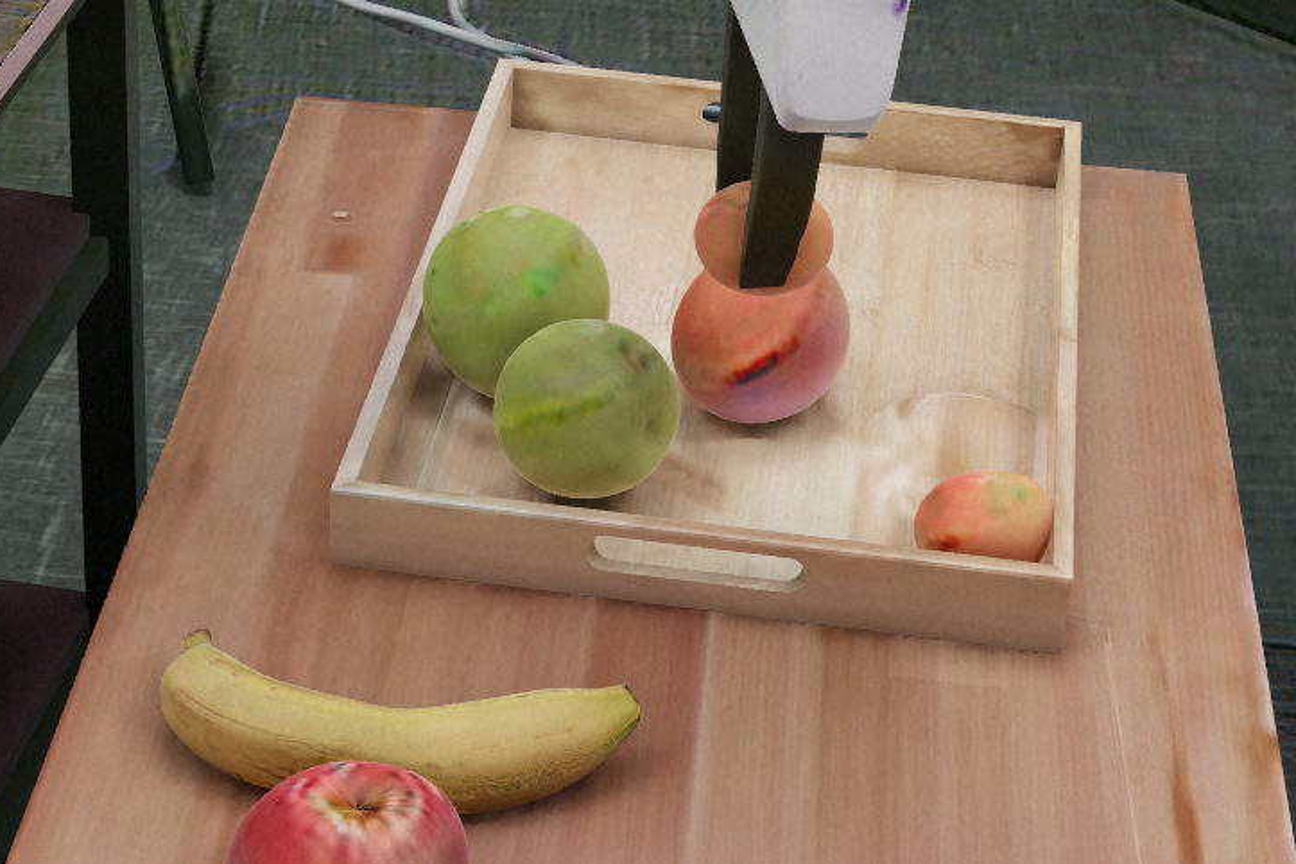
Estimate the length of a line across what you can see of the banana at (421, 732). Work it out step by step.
Actual span ≈ 16.1 cm
Edges: (159, 697), (605, 758)
Span in the image = √((605 - 159)² + (758 - 697)²) = 450 px
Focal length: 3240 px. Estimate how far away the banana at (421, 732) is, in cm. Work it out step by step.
Distance from the camera = focal length × actual span / span in the image = 3240 × 16.1 / 450 = 115.9 cm
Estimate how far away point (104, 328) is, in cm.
172.6
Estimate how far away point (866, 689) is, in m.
1.23
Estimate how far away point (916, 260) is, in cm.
152.3
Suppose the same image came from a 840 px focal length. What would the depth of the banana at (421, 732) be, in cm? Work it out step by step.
Distance from the camera = focal length × actual span / span in the image = 840 × 16.1 / 450 = 30.1 cm
